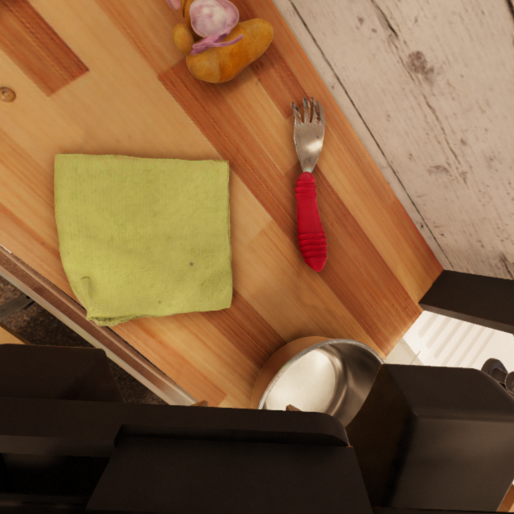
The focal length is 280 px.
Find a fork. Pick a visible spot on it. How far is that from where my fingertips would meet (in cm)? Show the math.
Where the fingertips would meet: at (246, 410), depth ~ 14.4 cm
Fork: at (312, 147), depth ~ 21.1 cm
Ahead = object depth - fingertip depth = 21.1 - 14.4 = 6.7 cm
Right of the fingertips ~ 4.5 cm
Down from the fingertips ~ -16.1 cm
Distance = sqrt(ahead**2 + right**2 + down**2) = sqrt(6.7**2 + 4.5**2 + (-16.1)**2) = 18.0 cm
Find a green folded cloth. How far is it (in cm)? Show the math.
Pixel: (164, 254)
Opposite edges: (140, 157), (145, 316)
Size in the image = sqrt((145 - 140)**2 + (316 - 157)**2) = 159 px
True size ~ 10.1 cm
Distance from the camera = focal length * true size / size in the image = 280 * 10.1 / 159 = 17.8 cm
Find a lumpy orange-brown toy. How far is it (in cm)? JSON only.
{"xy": [223, 38], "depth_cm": 16.3}
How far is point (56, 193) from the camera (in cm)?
16.1
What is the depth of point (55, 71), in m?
0.16
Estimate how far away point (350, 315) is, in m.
0.25
